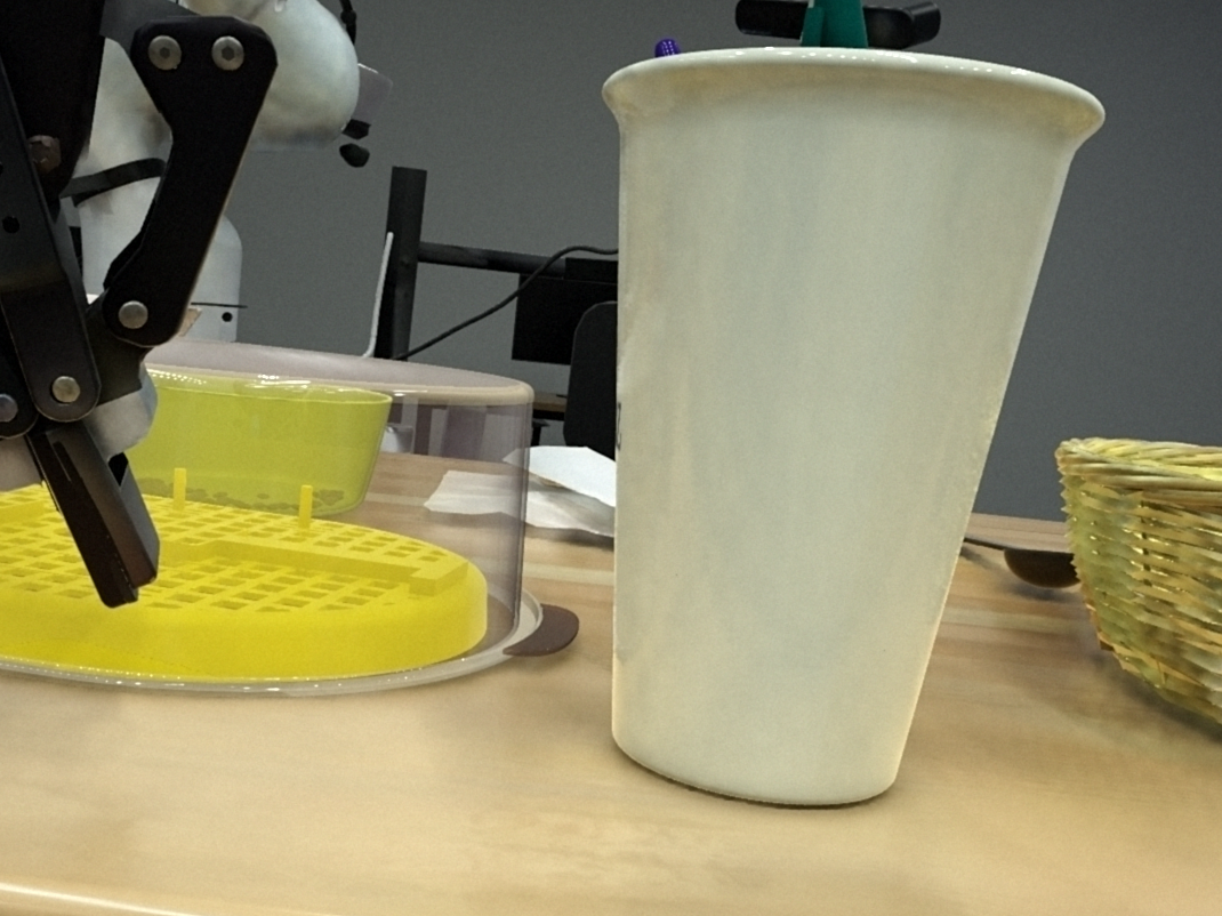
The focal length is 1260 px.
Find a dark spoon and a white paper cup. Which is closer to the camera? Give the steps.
Dark spoon: at (1056, 575), depth ≈ 48.1 cm
White paper cup: at (862, 219), depth ≈ 21.0 cm
Comparison: 21.0 < 48.1
Closer: white paper cup
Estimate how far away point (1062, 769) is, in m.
0.279
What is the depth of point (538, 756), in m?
0.252
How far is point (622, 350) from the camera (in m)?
0.246
